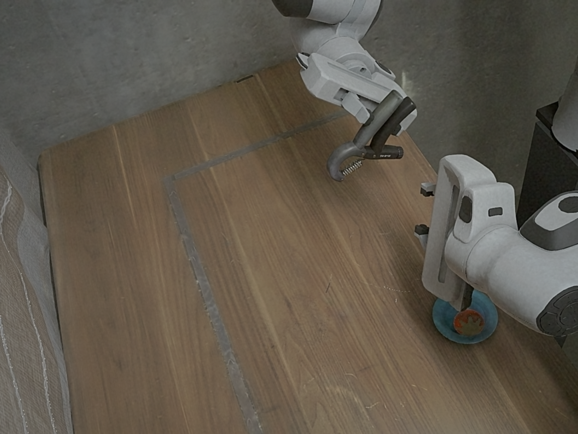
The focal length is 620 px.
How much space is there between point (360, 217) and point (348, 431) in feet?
1.28

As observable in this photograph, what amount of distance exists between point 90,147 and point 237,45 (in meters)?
0.40

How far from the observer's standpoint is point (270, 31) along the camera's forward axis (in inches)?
54.44

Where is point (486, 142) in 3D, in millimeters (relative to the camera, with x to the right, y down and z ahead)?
(604, -229, 1910)

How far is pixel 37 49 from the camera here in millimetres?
1239

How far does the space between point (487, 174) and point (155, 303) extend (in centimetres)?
61.4

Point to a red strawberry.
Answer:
[474,323]

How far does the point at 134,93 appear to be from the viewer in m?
1.38

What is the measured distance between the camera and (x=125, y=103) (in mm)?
1393

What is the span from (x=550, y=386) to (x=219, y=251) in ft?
1.94

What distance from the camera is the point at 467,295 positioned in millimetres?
833

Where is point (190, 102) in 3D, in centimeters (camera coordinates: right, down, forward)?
(-22.4, -25.9, 141.7)

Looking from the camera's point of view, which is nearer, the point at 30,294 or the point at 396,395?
the point at 396,395

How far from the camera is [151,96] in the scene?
1401 mm

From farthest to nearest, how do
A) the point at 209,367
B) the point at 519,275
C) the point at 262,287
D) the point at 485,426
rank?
1. the point at 262,287
2. the point at 209,367
3. the point at 485,426
4. the point at 519,275

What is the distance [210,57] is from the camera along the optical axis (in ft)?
4.53

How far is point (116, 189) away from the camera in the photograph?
1288 millimetres

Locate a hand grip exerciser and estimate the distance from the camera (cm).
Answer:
(382, 120), 86.2 cm

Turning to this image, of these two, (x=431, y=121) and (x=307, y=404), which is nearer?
(x=307, y=404)
